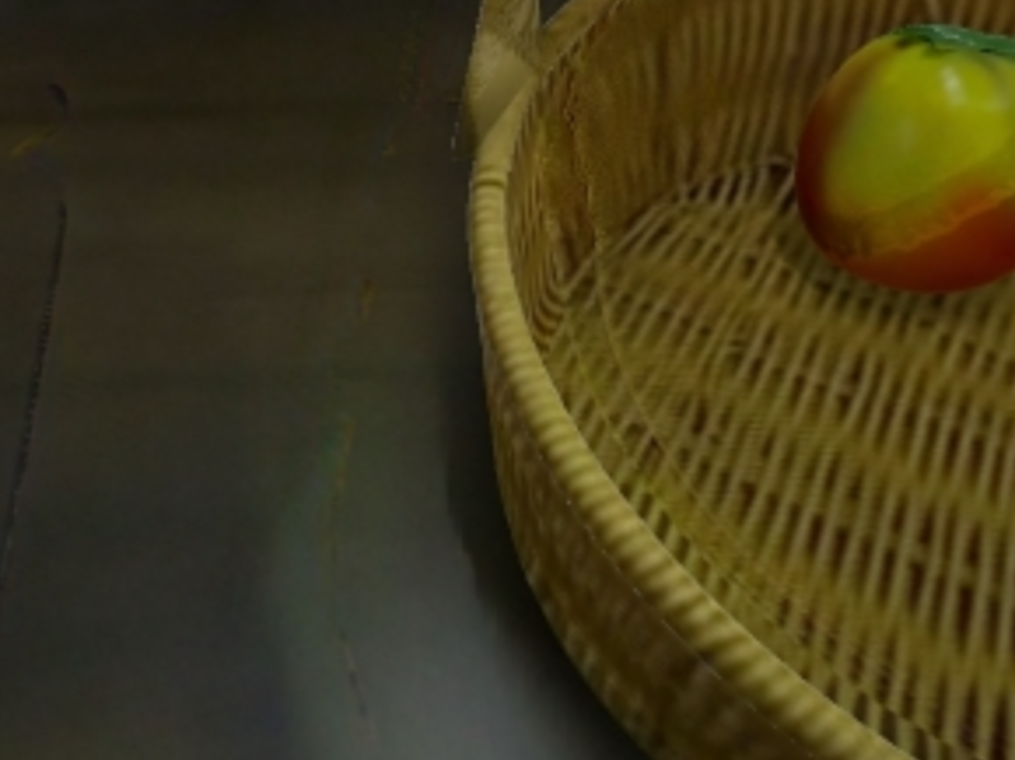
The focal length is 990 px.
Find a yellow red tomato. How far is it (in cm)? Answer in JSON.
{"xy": [918, 138], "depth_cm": 23.8}
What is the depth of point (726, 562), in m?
0.229
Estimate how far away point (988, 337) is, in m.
0.266
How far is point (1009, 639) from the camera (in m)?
0.216
